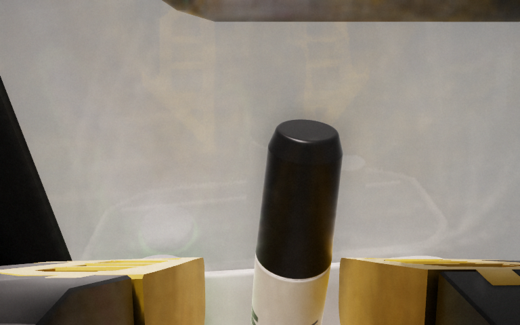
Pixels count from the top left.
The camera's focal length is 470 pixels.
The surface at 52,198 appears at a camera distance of 129 mm.
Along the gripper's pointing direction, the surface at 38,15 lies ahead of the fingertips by 10 mm.
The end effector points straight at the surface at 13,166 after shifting 67 mm left and 22 mm up.
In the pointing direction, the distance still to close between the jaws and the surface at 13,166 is 19 mm.
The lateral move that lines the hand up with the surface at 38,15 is 53 mm left.
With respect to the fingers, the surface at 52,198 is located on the left.
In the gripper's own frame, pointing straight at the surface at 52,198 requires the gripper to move up.
